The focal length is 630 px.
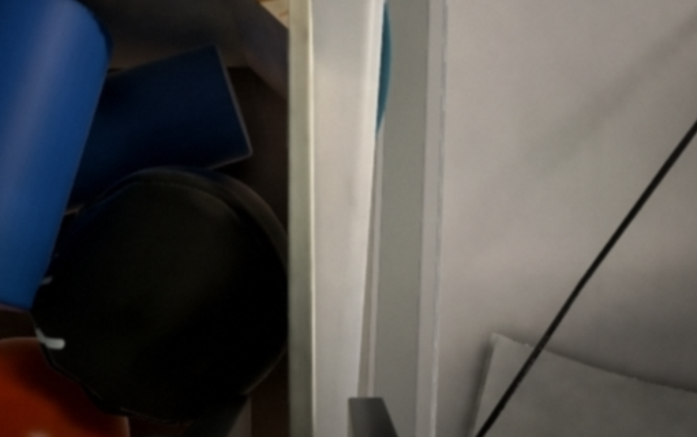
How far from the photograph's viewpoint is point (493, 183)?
303 millimetres

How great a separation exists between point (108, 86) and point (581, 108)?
23.7 cm

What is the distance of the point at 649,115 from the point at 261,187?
225mm

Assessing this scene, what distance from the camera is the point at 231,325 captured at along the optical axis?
0.392ft

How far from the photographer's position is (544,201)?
1.001 ft

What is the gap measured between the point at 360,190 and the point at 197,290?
0.071m

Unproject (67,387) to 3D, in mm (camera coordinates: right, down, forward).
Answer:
(-58, 35, 127)

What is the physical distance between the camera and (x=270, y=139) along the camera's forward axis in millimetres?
172

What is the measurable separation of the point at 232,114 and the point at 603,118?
8.87 inches

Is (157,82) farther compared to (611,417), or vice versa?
(611,417)

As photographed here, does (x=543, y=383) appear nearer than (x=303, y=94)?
No

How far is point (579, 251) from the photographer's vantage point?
30.6cm

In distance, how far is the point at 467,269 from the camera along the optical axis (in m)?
0.301

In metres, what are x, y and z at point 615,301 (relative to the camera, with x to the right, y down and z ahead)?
(0.129, 0.040, 0.307)

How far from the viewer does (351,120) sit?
0.178 meters

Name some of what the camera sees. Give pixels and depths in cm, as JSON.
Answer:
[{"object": "blue block", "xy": [36, 105], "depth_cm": 11.4}, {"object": "black ball", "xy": [142, 302], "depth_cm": 11.5}]

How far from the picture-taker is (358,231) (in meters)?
0.176

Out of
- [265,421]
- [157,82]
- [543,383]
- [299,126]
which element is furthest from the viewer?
[543,383]
